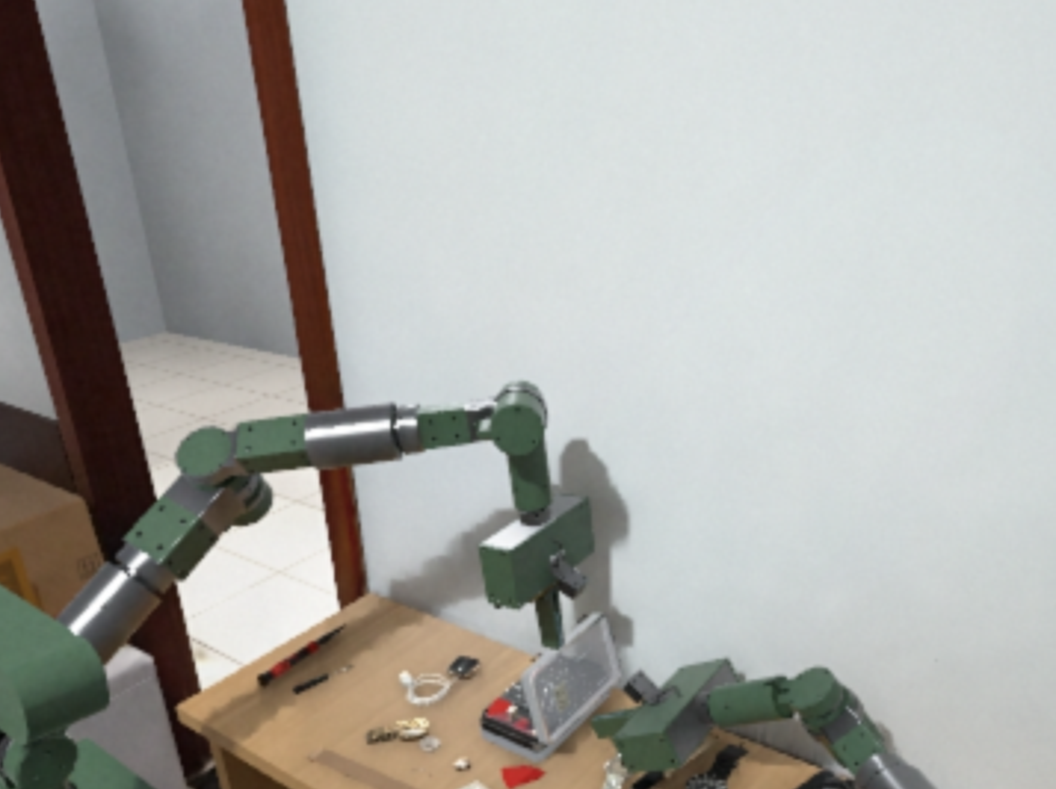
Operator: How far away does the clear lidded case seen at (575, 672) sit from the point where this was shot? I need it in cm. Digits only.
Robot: 108.3
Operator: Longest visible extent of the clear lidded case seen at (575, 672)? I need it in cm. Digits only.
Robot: 19.0
